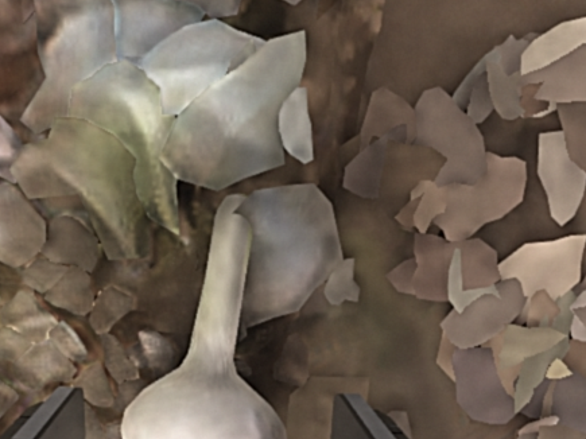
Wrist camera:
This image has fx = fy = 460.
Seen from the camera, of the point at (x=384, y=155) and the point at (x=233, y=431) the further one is the point at (x=384, y=155).
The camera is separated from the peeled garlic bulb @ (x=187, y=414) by twelve centimetres.
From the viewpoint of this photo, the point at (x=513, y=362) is nineteen centimetres away.
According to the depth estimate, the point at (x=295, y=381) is seventeen centimetres from the camera.
